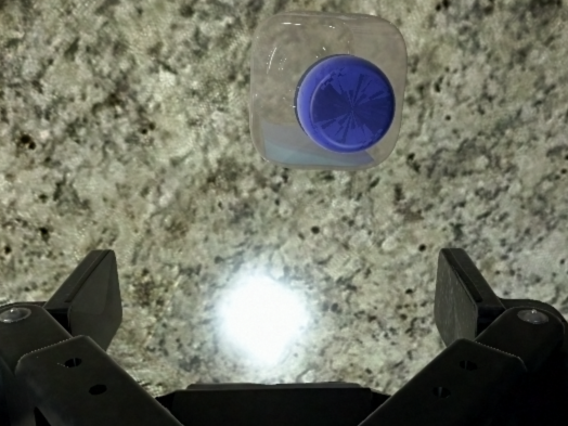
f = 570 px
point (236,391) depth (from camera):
9.2 centimetres
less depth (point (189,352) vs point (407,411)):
point (407,411)
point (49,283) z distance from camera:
38.5 centimetres
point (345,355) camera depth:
41.4 centimetres
